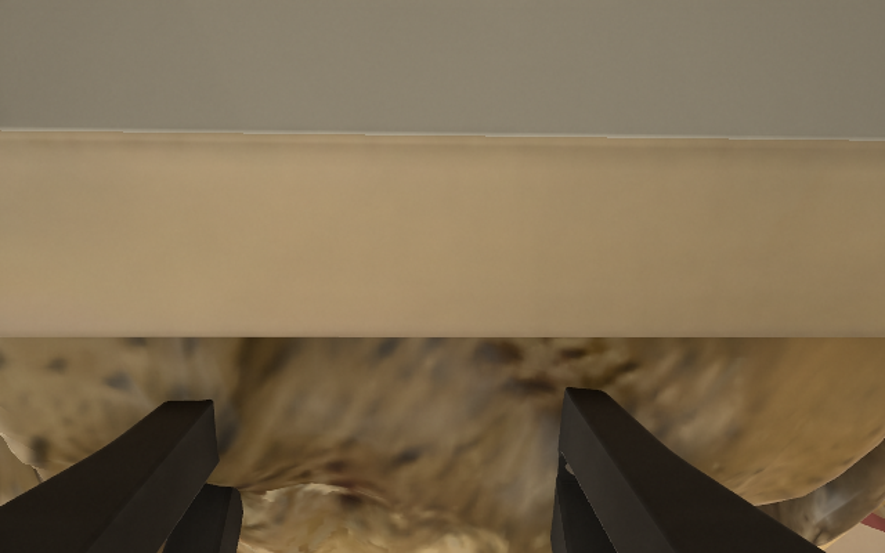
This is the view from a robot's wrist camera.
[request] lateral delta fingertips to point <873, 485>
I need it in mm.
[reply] 94 mm to the right
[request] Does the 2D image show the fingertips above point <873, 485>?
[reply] yes
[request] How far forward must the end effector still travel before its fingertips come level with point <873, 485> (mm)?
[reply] 13 mm
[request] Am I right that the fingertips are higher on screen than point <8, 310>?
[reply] no
